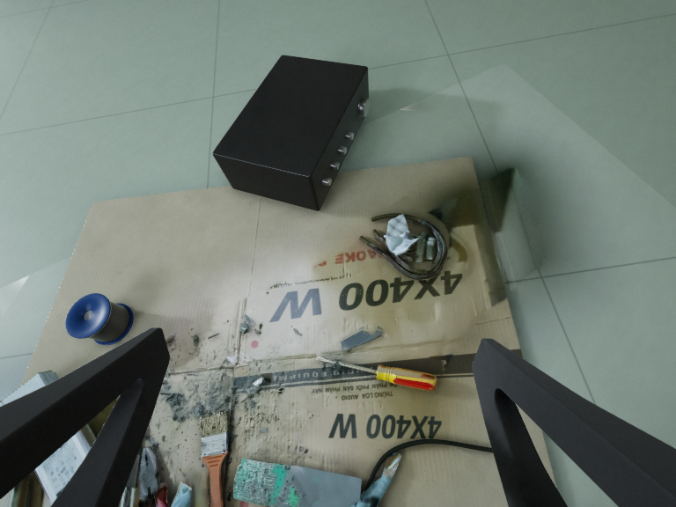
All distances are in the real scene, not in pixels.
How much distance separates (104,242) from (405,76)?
772mm

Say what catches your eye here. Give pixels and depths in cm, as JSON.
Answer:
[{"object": "amplifier", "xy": [290, 135], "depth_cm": 61.2}, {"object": "red handled pliers", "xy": [149, 489], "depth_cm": 48.3}, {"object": "blue patterned cloth", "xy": [388, 473], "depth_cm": 45.7}, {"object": "orange handled paint brush", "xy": [211, 437], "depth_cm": 50.3}]

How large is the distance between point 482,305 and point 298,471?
37.1cm

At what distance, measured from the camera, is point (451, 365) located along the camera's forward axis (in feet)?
1.701

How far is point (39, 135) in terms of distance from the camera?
0.869 meters

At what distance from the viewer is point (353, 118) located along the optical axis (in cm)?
68.3

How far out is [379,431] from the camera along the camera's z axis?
490 millimetres

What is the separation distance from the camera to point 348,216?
654mm

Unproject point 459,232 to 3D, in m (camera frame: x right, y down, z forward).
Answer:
(0.220, -0.038, 0.614)

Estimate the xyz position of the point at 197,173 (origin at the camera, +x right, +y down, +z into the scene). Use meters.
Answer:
(-0.314, -0.178, 0.755)

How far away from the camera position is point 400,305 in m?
0.567

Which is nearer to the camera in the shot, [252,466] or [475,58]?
[252,466]

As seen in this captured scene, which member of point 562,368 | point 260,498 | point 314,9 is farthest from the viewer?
point 314,9

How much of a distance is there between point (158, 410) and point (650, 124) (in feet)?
3.479

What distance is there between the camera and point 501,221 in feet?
2.050

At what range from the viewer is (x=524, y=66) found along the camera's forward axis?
0.791 m

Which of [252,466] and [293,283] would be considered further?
[293,283]

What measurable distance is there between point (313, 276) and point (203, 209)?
28.6 cm
